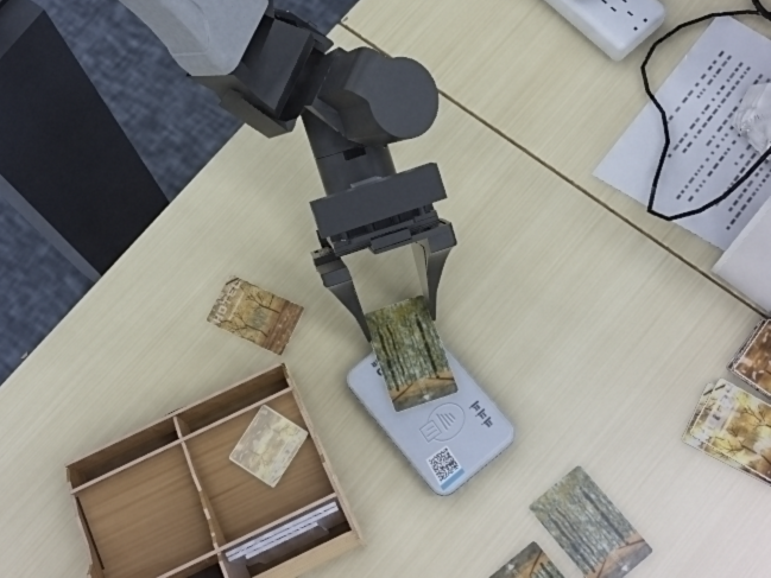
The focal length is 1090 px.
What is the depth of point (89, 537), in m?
0.834
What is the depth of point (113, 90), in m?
1.867
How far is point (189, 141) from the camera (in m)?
1.820
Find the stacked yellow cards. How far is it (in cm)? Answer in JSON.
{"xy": [747, 423], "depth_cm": 86.1}
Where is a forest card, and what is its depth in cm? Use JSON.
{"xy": [408, 348], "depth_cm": 88.6}
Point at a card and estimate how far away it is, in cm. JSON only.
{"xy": [593, 515], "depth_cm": 85.3}
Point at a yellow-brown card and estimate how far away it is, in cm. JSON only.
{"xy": [254, 309], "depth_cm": 93.7}
